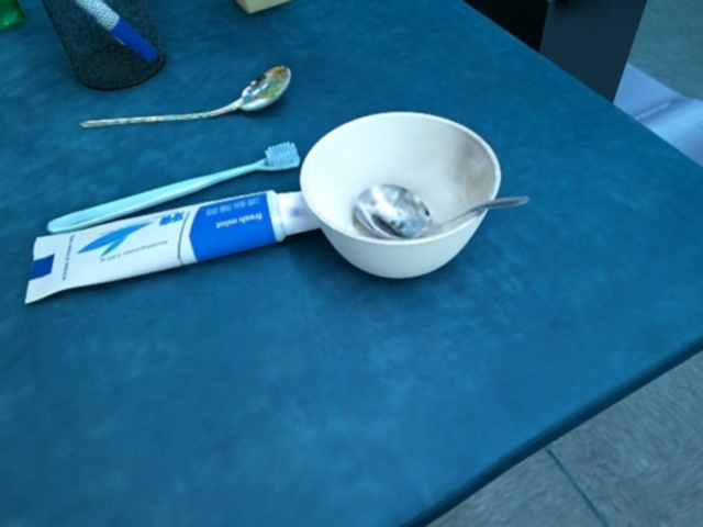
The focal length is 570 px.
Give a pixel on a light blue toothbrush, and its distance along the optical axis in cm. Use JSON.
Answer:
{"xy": [77, 221], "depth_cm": 40.4}

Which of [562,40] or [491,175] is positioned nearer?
[491,175]

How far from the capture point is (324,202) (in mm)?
374

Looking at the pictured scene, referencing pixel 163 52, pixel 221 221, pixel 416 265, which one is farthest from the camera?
pixel 163 52

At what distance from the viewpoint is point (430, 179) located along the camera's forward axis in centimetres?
39.6

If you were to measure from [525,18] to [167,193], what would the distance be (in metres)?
0.431

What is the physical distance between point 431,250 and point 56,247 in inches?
10.00

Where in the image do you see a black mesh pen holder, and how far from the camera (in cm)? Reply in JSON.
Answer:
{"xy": [124, 74], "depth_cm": 51.2}

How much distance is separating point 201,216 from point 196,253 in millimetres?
24

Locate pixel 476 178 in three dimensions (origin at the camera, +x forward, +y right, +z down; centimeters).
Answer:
(36.4, 7.9, -5.4)

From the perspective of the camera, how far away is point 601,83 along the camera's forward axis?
0.698 meters

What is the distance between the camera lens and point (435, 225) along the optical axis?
1.172 feet

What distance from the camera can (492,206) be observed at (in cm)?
30.2

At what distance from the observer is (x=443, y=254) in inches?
12.96

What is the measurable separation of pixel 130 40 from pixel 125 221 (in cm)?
22.0

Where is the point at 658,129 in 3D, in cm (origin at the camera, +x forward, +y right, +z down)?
(94.9, 50.7, -22.2)

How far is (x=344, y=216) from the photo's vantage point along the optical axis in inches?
15.37

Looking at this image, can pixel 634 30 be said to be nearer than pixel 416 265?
No

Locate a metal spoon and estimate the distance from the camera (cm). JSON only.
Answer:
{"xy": [386, 209], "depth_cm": 39.3}

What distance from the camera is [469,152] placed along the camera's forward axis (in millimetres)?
365
